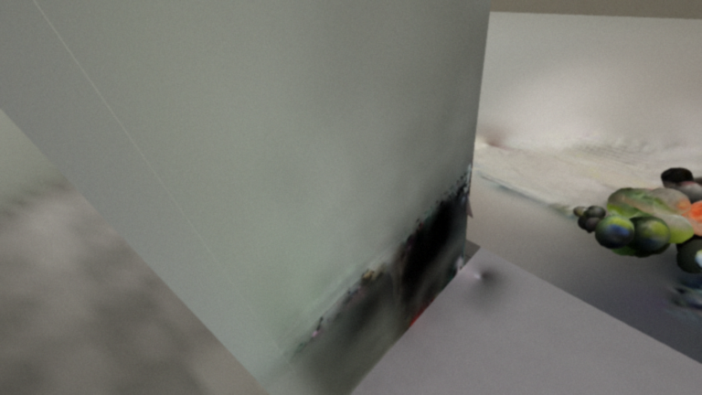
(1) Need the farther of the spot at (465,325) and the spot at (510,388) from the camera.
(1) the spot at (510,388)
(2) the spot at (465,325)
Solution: (2) the spot at (465,325)
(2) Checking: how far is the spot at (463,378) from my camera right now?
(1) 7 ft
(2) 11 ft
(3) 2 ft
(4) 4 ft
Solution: (1) 7 ft
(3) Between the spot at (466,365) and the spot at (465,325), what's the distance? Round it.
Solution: 1 ft.
